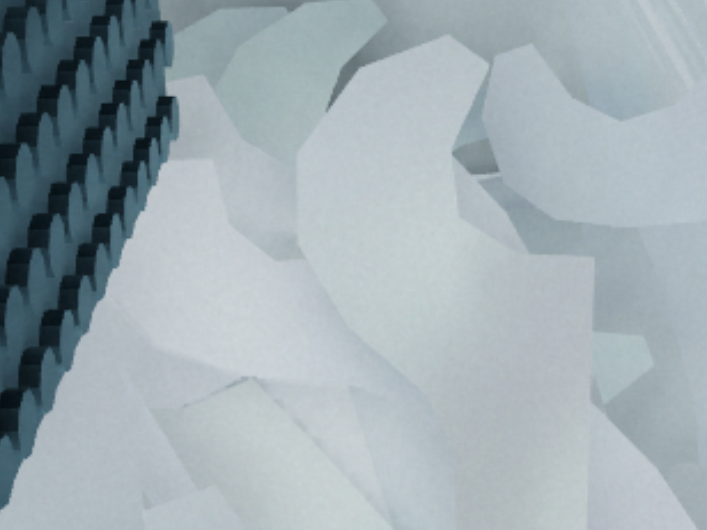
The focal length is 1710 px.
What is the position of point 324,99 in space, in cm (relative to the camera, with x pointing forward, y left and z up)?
(20.2, 0.3, 2.0)

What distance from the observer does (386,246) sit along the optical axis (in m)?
0.132

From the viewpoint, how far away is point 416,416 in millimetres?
167

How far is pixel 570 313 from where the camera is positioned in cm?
13.5

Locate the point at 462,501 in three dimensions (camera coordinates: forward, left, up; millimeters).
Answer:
(146, -9, -20)

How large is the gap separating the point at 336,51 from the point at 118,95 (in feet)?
0.332

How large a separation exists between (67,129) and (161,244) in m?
0.065

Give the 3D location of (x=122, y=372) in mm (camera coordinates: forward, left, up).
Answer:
(160, 21, -10)

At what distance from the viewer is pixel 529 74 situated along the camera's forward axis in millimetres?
175

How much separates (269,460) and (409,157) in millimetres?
49

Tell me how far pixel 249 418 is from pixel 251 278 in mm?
18

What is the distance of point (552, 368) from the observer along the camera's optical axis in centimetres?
13.8

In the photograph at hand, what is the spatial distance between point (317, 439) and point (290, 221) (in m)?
0.025

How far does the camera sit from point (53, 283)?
88mm

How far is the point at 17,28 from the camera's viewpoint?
0.257 feet

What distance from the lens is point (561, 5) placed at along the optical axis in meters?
0.210

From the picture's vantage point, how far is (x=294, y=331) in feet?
0.508
